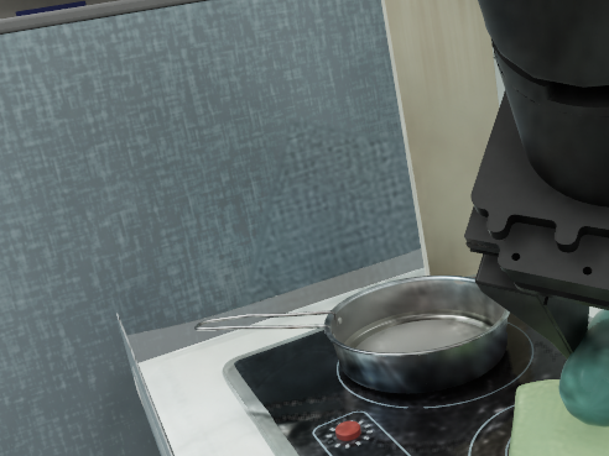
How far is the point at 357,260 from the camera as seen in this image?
597 millimetres

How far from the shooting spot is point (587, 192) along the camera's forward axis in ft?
0.612

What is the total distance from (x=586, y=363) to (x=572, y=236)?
7.1 centimetres

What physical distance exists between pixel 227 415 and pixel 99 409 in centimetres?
20.6

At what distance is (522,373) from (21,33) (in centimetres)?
38.6

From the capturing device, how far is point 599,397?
233mm

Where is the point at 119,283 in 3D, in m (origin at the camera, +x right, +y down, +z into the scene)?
(-0.140, 0.042, 0.526)

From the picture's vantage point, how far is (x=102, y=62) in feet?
1.610

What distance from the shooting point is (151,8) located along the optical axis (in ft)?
1.623

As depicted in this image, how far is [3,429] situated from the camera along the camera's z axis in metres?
0.515

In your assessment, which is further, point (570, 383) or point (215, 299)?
point (215, 299)

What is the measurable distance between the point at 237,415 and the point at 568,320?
0.193 m

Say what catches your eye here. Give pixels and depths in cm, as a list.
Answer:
- silver metal pot (386,328): 42.3 cm

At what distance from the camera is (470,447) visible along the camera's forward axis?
0.977 feet

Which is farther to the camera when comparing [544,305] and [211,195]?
[211,195]

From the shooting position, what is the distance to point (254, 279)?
1.855 feet

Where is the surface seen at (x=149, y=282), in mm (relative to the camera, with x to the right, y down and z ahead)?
(-119, 42, 534)

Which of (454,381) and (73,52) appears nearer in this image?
(454,381)
